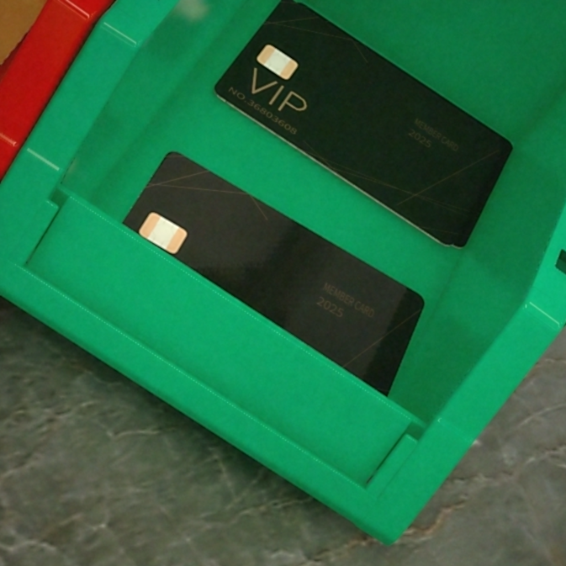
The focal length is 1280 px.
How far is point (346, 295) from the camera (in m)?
0.361
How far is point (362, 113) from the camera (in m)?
0.399
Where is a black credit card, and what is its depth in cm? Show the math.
Location: (402, 151)
Edges: (247, 43), (478, 195)
Size in the image = √((478 - 247)² + (195 - 43)²) = 277 px
True size ≈ 8.6 cm
Depth = focal length · true size / size in the image = 1280 · 8.6 / 277 = 39.7 cm
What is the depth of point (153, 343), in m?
0.295
